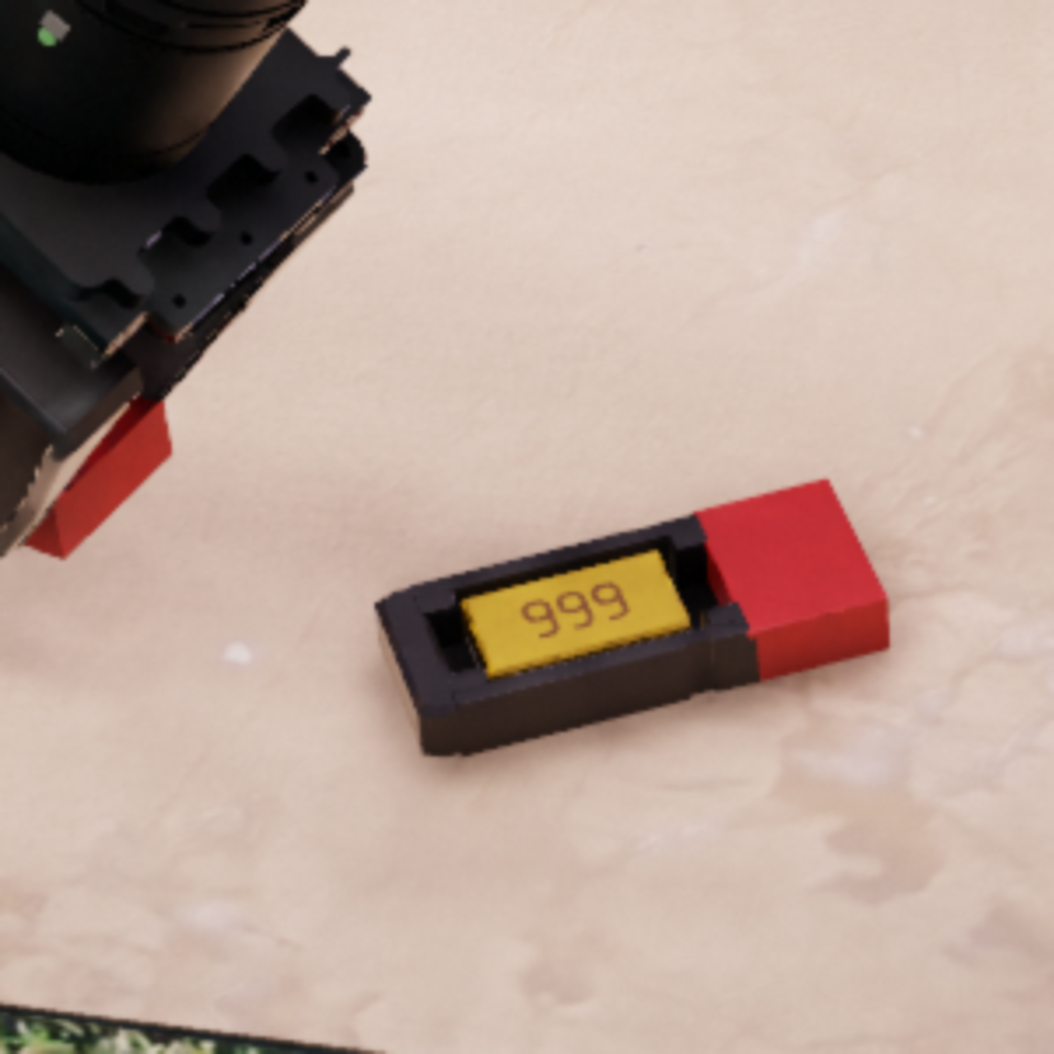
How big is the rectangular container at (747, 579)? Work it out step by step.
Real size ≈ 9.5 cm
Edges: (392, 681), (867, 561)
Apparent size = √((867 − 392)² + (681 − 561)²) = 490 px
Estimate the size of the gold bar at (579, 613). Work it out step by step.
Real size ≈ 4.1 cm
Edges: (470, 641), (675, 590)
Apparent size = √((675 − 470)² + (641 − 590)²) = 211 px
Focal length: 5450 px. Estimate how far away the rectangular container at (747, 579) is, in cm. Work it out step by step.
Distance = focal length × real size ÷ apparent size = 5450 × 9.5 ÷ 490 = 105.7 cm
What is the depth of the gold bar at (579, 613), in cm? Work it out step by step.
Distance = focal length × real size ÷ apparent size = 5450 × 4.1 ÷ 211 = 105.9 cm
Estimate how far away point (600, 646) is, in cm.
104.6
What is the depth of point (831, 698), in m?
1.045
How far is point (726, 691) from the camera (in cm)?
105.0
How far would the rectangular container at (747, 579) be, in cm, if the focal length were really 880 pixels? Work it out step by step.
Distance = focal length × real size ÷ apparent size = 880 × 9.5 ÷ 490 = 17.1 cm
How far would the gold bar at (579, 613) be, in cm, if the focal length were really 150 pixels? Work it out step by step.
Distance = focal length × real size ÷ apparent size = 150 × 4.1 ÷ 211 = 2.9 cm
